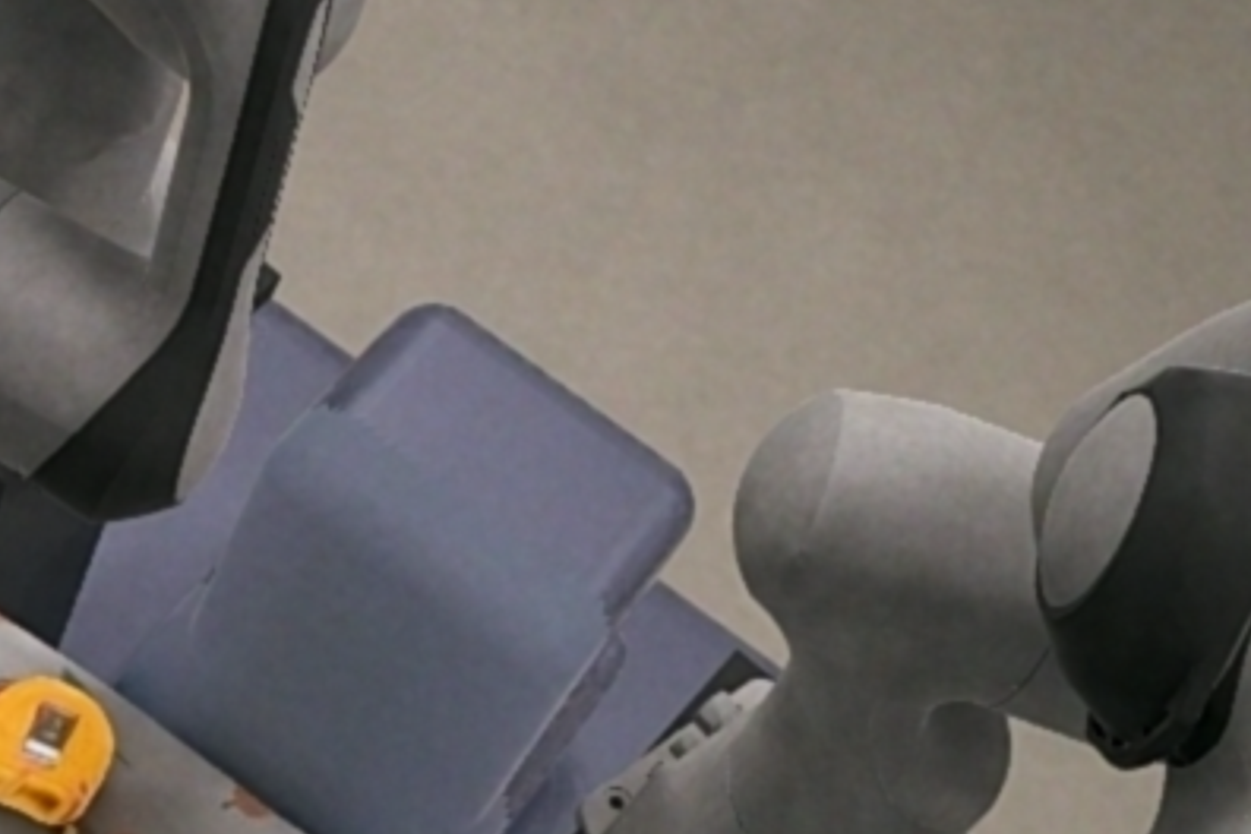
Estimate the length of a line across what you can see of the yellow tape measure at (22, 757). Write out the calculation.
True size ≈ 6.6 cm
Endpoints: (8, 805), (47, 679)
Apparent size = √((47 - 8)² + (805 - 679)²) = 132 px
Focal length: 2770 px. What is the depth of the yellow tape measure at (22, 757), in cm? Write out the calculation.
Distance = focal length × true size / apparent size = 2770 × 6.6 / 132 = 138.5 cm
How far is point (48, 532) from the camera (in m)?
1.588
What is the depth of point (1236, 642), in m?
0.774
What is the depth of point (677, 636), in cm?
202.1
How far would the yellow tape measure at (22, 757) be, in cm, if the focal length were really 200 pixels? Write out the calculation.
Distance = focal length × true size / apparent size = 200 × 6.6 / 132 = 10.0 cm
